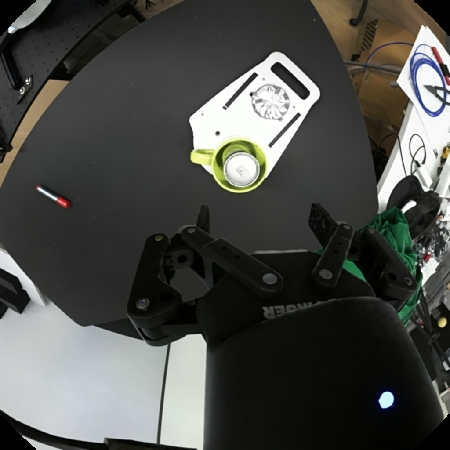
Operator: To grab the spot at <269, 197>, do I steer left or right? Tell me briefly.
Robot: It's right for the spot at <269, 197>.
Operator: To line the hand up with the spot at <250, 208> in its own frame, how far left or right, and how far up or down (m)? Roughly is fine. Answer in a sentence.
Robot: Move the gripper 0.03 meters to the right and 0.12 meters down.
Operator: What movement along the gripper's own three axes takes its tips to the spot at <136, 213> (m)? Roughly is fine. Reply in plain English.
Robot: Approximately 0.24 meters to the left, 0.13 meters down and 0.25 meters forward.
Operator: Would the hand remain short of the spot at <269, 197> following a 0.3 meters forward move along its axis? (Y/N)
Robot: N
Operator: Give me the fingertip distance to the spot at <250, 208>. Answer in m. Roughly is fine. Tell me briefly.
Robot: Around 0.28 meters, I'd say.
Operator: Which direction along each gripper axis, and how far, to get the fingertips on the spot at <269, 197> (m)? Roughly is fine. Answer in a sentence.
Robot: Shift 0.07 meters to the right, 0.10 meters down and 0.25 meters forward.
